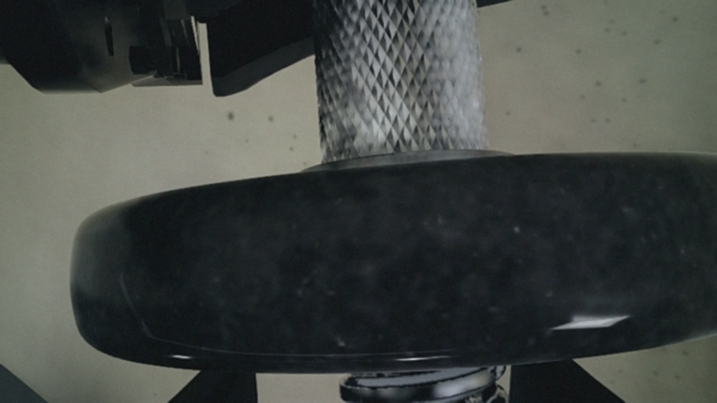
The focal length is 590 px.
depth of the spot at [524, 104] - 20.3 centimetres.
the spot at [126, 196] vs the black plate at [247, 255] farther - The spot at [126, 196].
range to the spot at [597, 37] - 18.9 centimetres.
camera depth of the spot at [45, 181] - 33.0 centimetres.
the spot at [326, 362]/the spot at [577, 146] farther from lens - The spot at [577, 146].
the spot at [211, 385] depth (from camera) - 10.0 centimetres.
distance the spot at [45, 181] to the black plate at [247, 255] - 33.1 centimetres.
